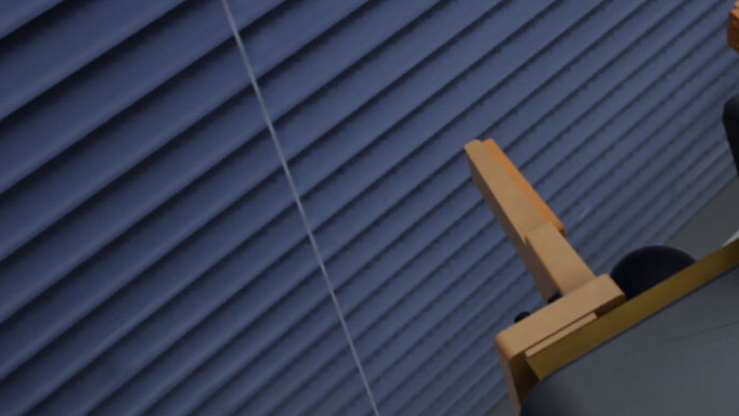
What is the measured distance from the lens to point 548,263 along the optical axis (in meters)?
0.207

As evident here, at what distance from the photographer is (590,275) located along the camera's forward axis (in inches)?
7.97

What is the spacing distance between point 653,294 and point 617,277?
326 millimetres

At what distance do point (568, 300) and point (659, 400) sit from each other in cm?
2.9

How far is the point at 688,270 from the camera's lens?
0.189m

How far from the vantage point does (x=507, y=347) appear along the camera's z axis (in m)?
0.188

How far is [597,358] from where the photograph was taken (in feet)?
0.581

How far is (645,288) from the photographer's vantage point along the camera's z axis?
0.491 m

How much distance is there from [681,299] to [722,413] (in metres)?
0.024

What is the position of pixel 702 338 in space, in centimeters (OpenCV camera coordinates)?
(6.1, 2.4, 17.4)

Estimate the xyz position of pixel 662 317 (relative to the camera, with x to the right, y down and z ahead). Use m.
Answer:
(0.055, 0.021, 0.179)

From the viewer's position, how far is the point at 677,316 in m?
0.178

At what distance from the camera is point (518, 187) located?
0.746ft

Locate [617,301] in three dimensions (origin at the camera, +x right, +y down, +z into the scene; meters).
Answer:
(0.050, 0.019, 0.190)

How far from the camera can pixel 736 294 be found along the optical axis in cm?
17.8

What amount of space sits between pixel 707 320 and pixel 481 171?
73mm
